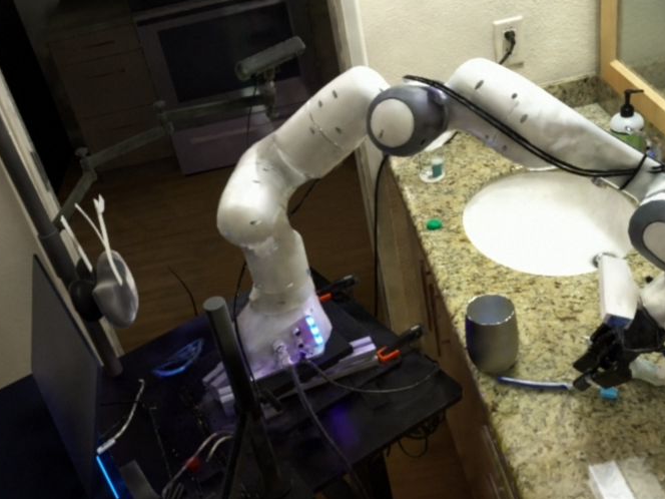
Looking through the camera, the cabinet drawer at (497, 460) is about 1.3 metres away.
Pixel (342, 355) has a depth from the camera of 1.5 metres.
Relative to the camera, pixel (600, 83) sits at a depth of 2.0 metres.
For pixel (558, 26) versus the silver metal cup at (485, 318), closer to the camera is the silver metal cup at (485, 318).
The z-distance from the camera to pixel (429, 406) is 1.5 metres.
Between pixel (366, 474) and pixel (89, 301), the lens is nearest to pixel (89, 301).
Pixel (395, 327) lies at roughly 2.5 metres from the camera.
